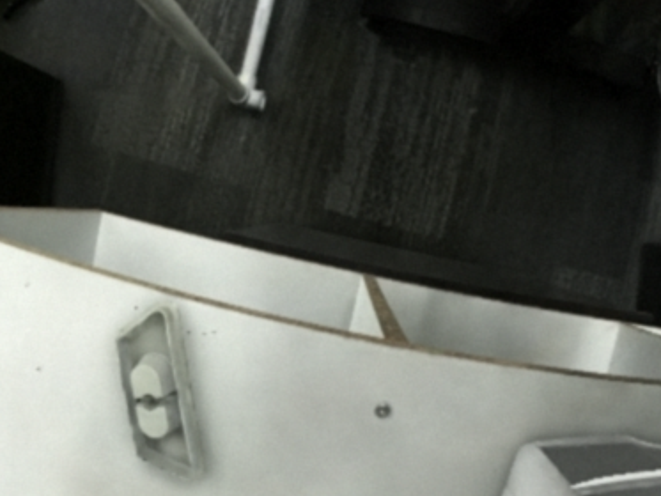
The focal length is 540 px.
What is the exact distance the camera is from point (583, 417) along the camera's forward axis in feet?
0.838

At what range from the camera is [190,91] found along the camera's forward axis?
1.086 meters

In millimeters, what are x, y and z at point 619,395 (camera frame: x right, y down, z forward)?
(151, 82, 255)

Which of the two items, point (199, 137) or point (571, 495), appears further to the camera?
point (199, 137)

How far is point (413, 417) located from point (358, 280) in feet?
0.991

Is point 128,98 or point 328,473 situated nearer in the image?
point 328,473

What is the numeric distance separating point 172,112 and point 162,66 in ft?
0.351

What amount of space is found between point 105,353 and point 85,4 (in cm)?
111.7

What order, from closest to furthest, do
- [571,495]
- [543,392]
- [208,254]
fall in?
1. [571,495]
2. [543,392]
3. [208,254]

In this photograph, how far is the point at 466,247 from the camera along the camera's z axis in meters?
1.092

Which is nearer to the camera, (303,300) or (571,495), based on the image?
(571,495)

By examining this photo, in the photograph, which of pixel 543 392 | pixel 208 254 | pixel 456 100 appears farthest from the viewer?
pixel 456 100

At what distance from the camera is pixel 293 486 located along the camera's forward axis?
26.0 centimetres

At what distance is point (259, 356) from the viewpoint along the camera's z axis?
10.10 inches

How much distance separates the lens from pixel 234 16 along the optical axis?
1.074m

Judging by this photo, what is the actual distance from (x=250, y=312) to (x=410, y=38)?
95.6 centimetres

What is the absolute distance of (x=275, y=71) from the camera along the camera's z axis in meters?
1.079

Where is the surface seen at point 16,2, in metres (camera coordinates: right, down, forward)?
(-0.773, -0.574, 1.076)

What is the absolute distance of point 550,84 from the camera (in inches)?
41.94

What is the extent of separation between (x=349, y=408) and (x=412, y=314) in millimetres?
308

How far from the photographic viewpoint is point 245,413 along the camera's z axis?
0.848ft

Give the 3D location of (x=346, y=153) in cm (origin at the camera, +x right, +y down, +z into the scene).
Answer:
(3.2, -19.1, 108.6)

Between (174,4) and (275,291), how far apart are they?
34.5cm
